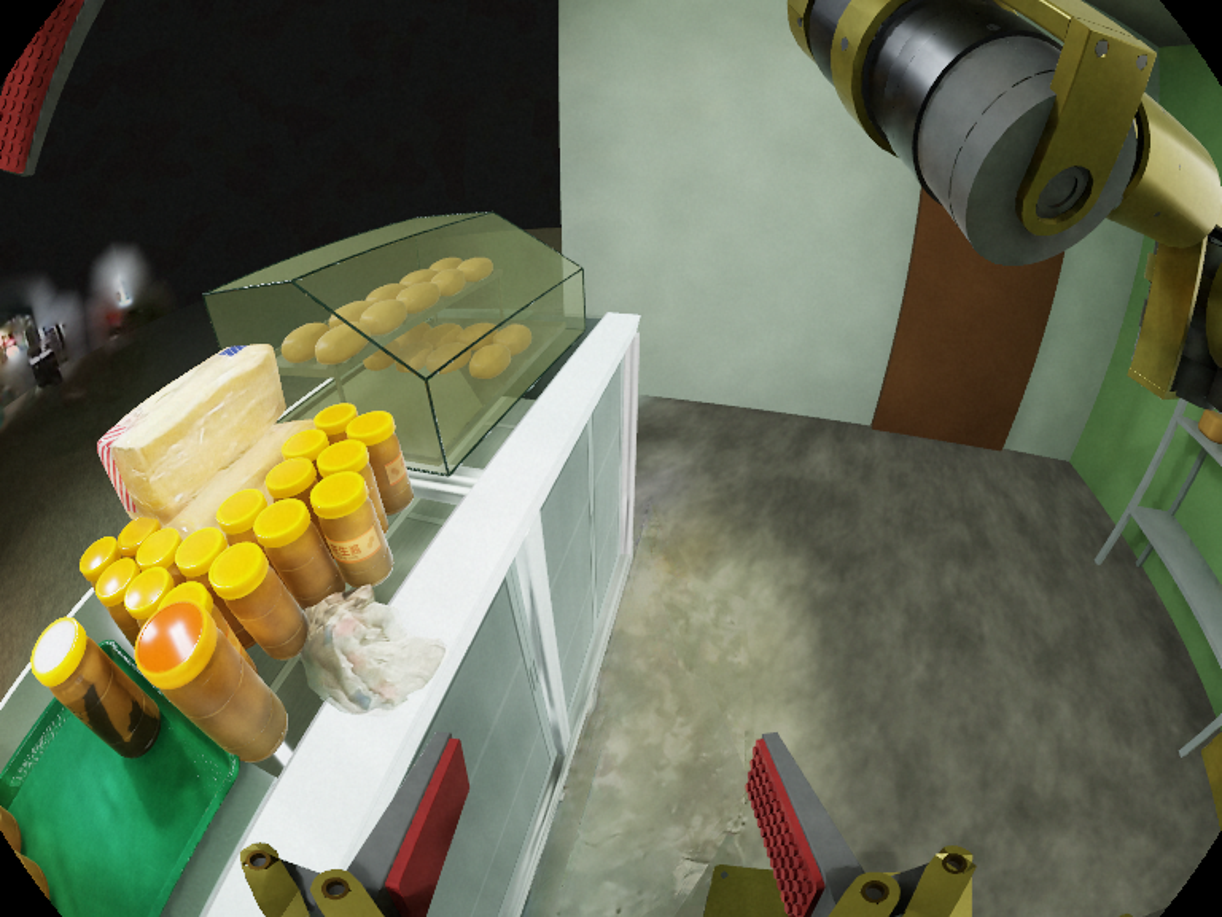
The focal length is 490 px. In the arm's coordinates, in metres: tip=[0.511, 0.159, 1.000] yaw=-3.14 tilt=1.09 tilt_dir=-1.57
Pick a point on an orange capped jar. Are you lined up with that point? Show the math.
Orange capped jar: pixel (241, 729)
Spot straight below the gripper: (608, 912)
Error right in the image ≈ -0.283 m
Error up in the image ≈ 0.037 m
Image right, in the arm's axes = (cos(yaw), sin(yaw)) = (cos(-3.14), sin(-3.14)) = (-1.000, -0.002)
Image up, in the arm's axes = (-sin(yaw), cos(yaw)) = (0.002, -1.000)
Move = error right · image right + error up · image up = -0.283 · (-1.000, -0.002) + 0.037 · (0.002, -1.000) = (0.283, -0.036) m
Target = tip + move = (0.511, 0.159) + (0.283, -0.036) = (0.794, 0.123) m
Length of the move = √(0.283² + (-0.036)²) = 0.285 m
Lined up (within 0.02 m)? 0.285 ≥ 0.02, so no
